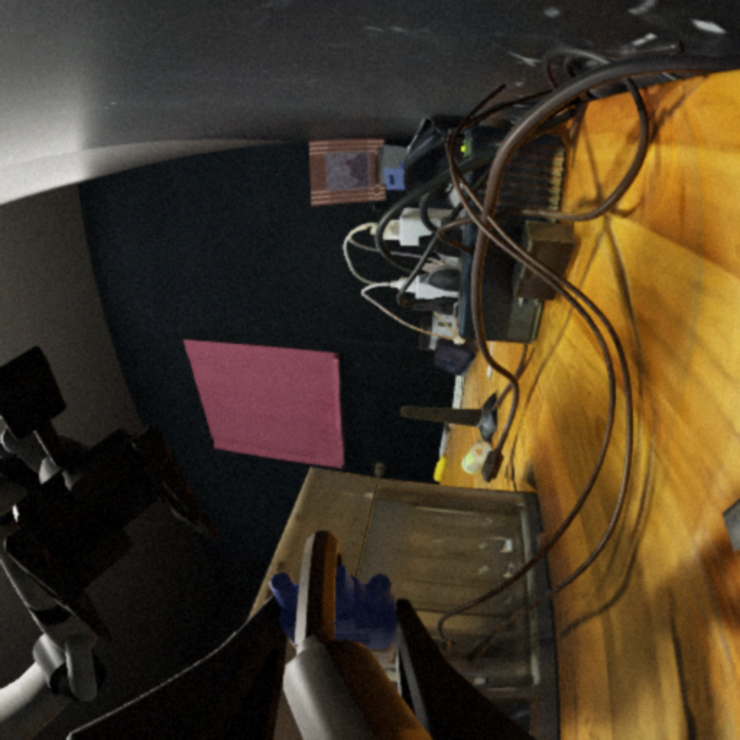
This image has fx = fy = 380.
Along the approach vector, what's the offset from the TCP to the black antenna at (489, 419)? 35.2 cm.
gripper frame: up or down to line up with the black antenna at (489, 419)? Down.
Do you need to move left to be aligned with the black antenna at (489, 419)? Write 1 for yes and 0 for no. 0
